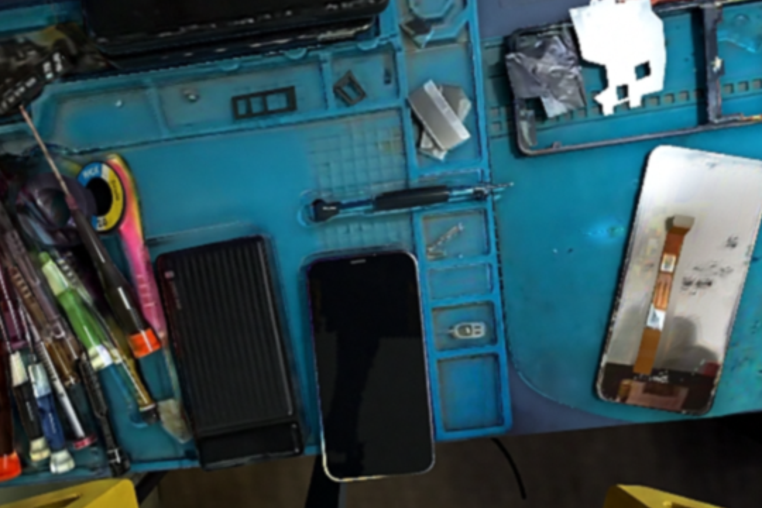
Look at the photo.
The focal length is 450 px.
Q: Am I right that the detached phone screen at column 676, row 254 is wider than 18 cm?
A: No.
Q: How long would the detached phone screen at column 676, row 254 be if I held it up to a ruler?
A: 15.6 cm.
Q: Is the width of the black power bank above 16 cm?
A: No.
